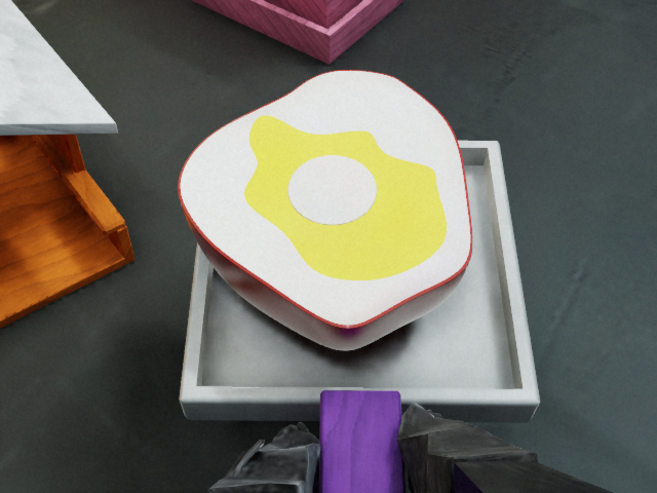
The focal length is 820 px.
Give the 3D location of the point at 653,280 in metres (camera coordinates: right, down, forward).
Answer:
(0.089, 0.009, 0.226)

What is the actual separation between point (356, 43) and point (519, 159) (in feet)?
0.25

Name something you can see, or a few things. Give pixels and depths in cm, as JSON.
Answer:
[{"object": "pink wooden box", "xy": [315, 39], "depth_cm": 27.9}, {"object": "halved apple", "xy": [382, 210], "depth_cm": 14.6}]

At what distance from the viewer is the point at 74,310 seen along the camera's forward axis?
0.706 ft

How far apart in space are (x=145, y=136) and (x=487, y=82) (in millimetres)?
115

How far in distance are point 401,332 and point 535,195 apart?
102mm

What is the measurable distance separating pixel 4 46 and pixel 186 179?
0.259 feet

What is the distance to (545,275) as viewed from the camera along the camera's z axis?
0.743ft

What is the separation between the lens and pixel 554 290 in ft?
0.73

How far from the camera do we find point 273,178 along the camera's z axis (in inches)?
5.91

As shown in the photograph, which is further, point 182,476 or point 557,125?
point 557,125

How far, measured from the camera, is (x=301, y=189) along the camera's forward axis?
14.8 centimetres

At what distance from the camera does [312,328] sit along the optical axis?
5.44 inches

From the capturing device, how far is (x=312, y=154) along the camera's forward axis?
0.15 metres

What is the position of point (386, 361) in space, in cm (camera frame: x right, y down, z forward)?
(1.1, 2.2, 15.7)

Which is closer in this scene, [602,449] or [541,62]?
[602,449]

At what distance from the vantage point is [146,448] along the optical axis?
191 mm

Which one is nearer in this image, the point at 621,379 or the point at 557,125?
the point at 621,379
